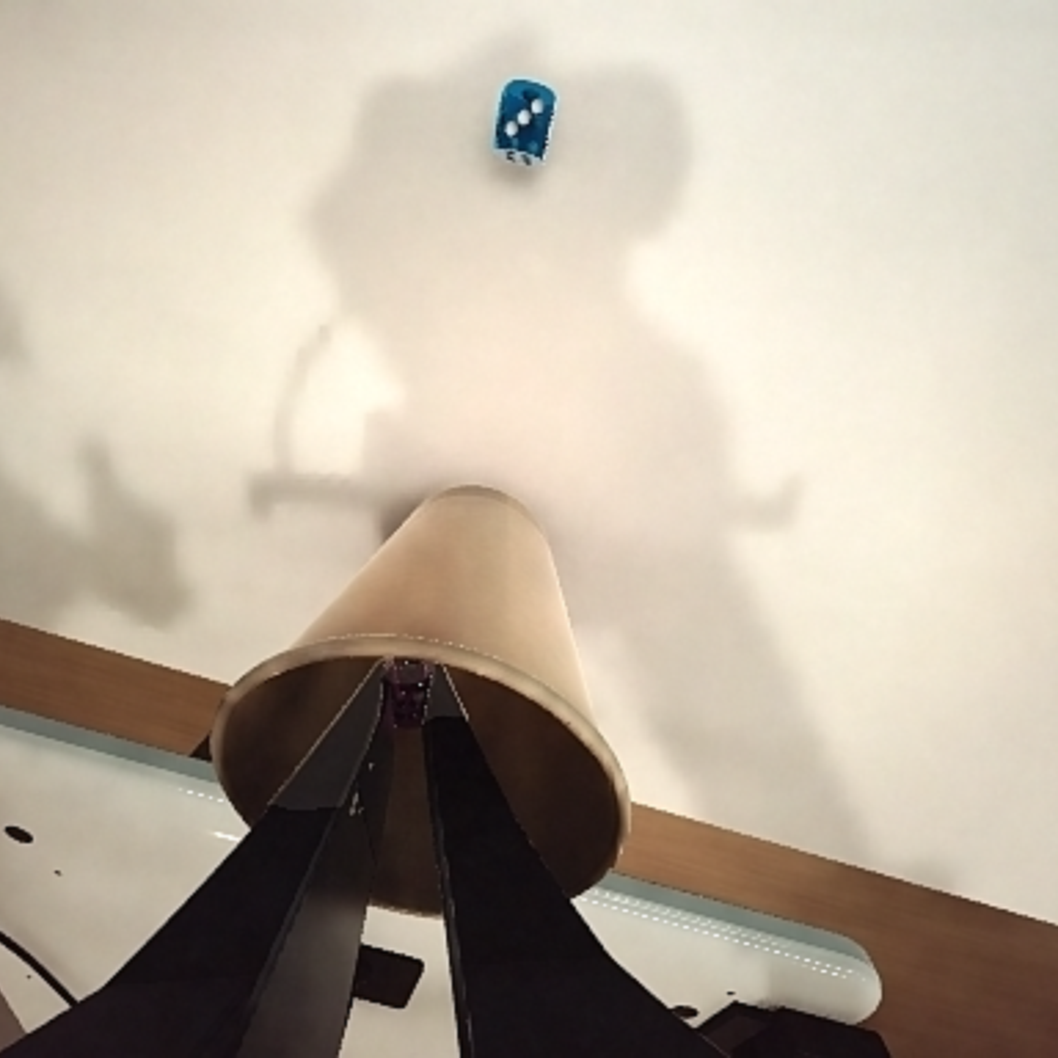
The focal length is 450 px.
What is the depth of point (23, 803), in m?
0.284
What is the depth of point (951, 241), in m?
0.110
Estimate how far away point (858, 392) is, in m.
0.127
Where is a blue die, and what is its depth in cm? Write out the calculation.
Pixel: (522, 111)
Endpoints: (495, 116), (550, 127)
Apparent size = √((550 − 495)² + (127 − 116)²) = 56 px
Real size ≈ 1.2 cm
Distance from the camera = focal length × real size ÷ apparent size = 450 × 1.2 ÷ 56 = 9.6 cm
